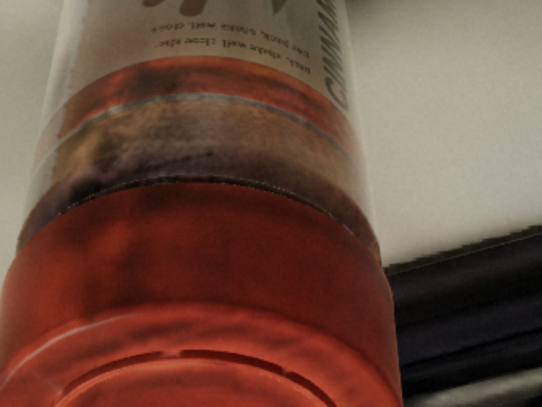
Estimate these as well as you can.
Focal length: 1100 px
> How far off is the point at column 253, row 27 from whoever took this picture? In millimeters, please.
around 163 mm
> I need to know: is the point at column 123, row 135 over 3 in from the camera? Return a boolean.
true
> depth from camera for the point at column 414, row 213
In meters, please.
around 0.279 m
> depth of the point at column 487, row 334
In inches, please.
around 11.3 in
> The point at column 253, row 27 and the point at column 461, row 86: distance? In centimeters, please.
around 9.9 cm
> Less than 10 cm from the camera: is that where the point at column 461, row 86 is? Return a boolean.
false
